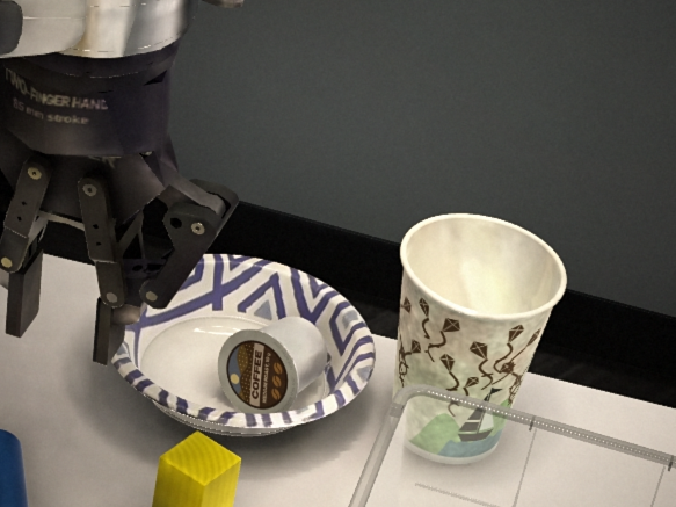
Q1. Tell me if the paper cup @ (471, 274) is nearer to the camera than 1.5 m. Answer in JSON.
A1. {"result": true}

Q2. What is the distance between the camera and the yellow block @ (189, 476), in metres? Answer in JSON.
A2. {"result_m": 1.026}

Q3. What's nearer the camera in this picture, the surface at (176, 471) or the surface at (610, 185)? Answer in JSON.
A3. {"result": "surface at (176, 471)"}

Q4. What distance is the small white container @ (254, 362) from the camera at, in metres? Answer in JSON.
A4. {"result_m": 1.146}

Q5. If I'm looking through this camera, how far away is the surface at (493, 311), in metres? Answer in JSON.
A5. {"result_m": 1.173}

